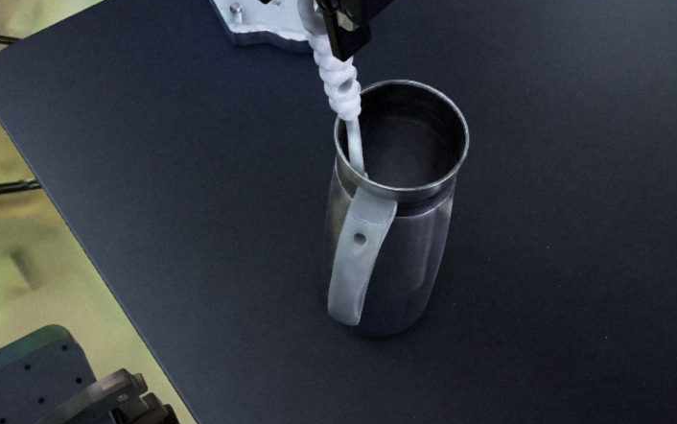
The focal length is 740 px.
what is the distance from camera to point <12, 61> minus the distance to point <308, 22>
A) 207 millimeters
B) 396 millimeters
B
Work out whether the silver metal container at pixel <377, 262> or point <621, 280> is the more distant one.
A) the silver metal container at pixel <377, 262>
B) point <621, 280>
B
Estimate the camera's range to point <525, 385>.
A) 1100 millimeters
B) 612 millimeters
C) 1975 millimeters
B
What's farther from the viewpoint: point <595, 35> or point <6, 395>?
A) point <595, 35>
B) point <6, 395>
A
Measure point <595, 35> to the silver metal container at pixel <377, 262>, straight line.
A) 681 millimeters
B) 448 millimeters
B
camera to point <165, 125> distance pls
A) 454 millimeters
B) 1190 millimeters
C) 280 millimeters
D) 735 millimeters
D
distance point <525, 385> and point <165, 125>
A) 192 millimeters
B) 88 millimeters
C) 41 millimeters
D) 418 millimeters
D
